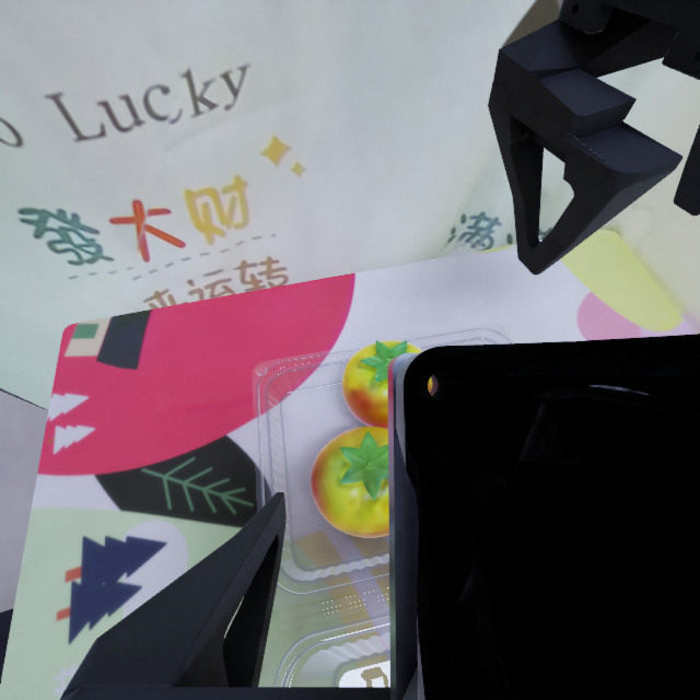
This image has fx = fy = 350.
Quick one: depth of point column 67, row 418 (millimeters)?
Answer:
about 296 mm
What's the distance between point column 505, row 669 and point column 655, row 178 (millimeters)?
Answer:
about 135 mm
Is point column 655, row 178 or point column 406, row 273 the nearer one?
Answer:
point column 655, row 178
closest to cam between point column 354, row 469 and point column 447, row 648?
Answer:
point column 447, row 648
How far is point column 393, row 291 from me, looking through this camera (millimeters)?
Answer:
about 361 mm
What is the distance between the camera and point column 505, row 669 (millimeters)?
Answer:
about 16 mm
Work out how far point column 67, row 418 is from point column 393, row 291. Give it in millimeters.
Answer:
about 315 mm
